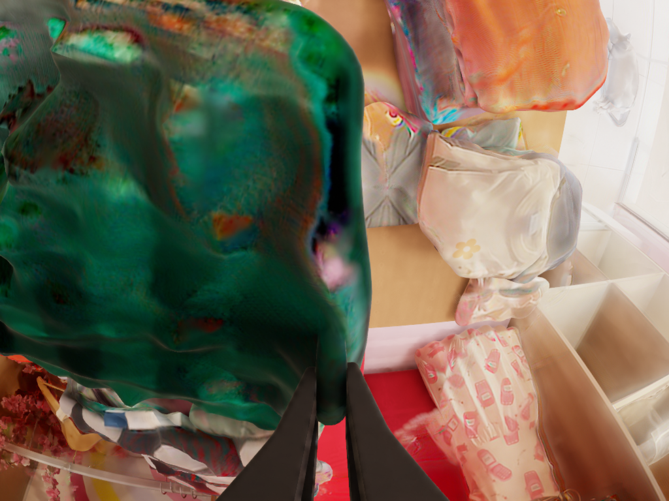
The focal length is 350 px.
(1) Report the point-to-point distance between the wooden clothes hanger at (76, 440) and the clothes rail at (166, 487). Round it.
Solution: About 30 cm
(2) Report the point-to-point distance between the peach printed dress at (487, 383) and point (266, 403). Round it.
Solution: About 78 cm
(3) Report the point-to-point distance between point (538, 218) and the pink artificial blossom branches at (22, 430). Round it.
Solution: About 135 cm
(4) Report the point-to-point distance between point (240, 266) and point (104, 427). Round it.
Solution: About 19 cm
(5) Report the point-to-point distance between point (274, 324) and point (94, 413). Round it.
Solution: About 19 cm
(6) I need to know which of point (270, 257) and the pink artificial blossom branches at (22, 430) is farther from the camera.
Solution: The pink artificial blossom branches at (22, 430)
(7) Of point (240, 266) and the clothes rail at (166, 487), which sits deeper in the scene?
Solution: The clothes rail at (166, 487)
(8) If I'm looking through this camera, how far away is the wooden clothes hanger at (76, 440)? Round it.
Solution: About 62 cm
